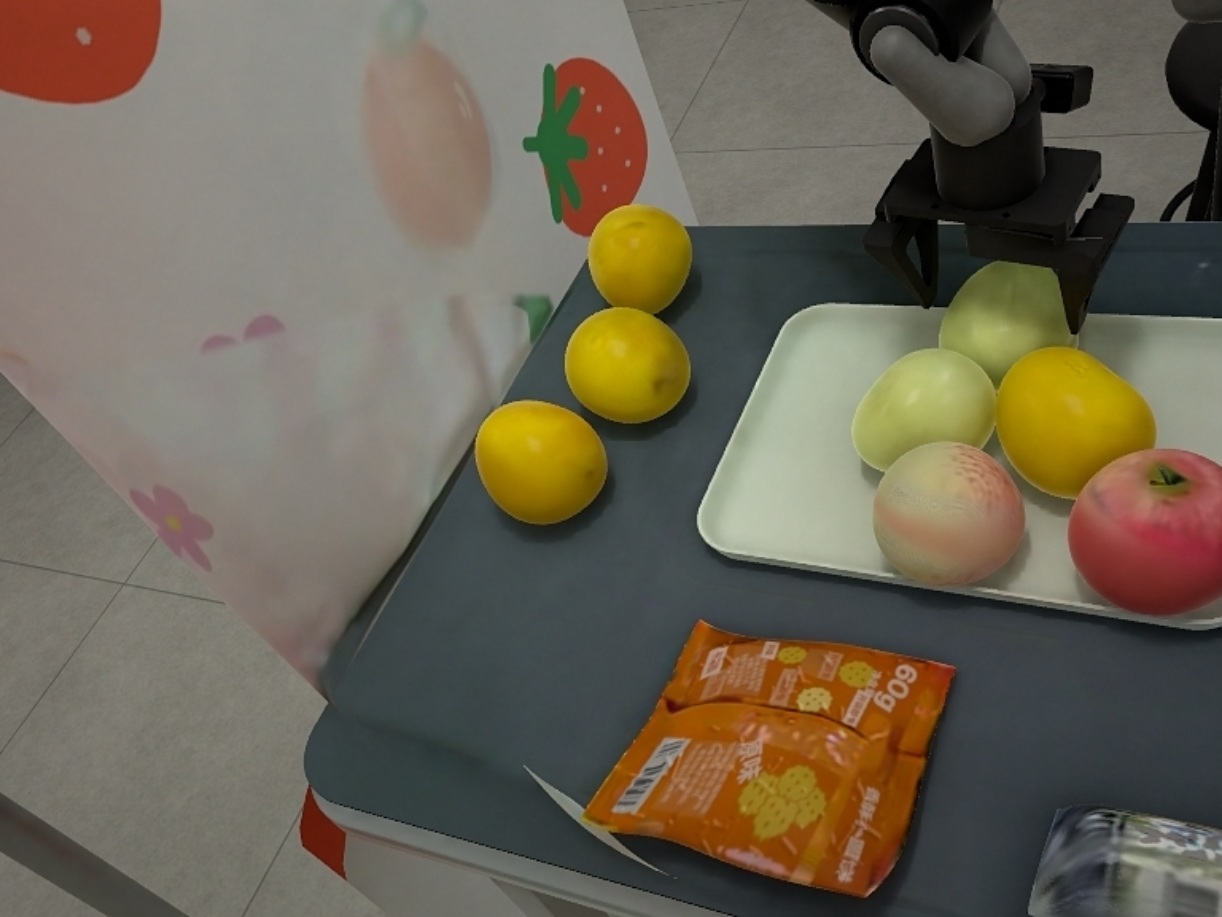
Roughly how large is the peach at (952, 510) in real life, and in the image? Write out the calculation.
Actual size ≈ 7.9 cm
Endpoints: (880, 547), (1013, 480)
Apparent size = √((1013 - 880)² + (547 - 480)²) = 149 px
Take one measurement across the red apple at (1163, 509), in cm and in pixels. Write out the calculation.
Actual size ≈ 8.3 cm
Endpoints: (1163, 448), (1163, 616)
Apparent size = 616 - 448 = 168 px
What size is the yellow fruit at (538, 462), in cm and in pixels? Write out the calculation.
Actual size ≈ 8.5 cm
Endpoints: (475, 462), (607, 462)
Apparent size = 607 - 475 = 132 px
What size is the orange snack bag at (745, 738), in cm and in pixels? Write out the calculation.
Actual size ≈ 14.6 cm
Endpoints: (652, 713), (920, 787)
Apparent size = √((920 - 652)² + (787 - 713)²) = 278 px
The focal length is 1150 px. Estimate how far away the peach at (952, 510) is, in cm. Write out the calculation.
Depth = focal length · actual size / apparent size = 1150 · 7.9 / 149 = 61.0 cm
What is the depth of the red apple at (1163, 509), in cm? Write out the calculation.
Depth = focal length · actual size / apparent size = 1150 · 8.3 / 168 = 56.8 cm
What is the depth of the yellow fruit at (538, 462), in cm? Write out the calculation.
Depth = focal length · actual size / apparent size = 1150 · 8.5 / 132 = 74.1 cm
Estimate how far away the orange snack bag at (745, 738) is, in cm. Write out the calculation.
Depth = focal length · actual size / apparent size = 1150 · 14.6 / 278 = 60.4 cm
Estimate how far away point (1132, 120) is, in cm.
202.3
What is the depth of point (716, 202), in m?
2.233
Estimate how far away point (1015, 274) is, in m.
0.691
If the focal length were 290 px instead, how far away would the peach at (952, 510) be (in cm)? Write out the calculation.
Depth = focal length · actual size / apparent size = 290 · 7.9 / 149 = 15.4 cm
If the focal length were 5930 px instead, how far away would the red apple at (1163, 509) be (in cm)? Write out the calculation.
Depth = focal length · actual size / apparent size = 5930 · 8.3 / 168 = 293.0 cm
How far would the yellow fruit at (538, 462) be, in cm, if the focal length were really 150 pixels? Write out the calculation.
Depth = focal length · actual size / apparent size = 150 · 8.5 / 132 = 9.7 cm
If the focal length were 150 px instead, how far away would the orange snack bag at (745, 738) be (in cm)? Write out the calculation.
Depth = focal length · actual size / apparent size = 150 · 14.6 / 278 = 7.9 cm
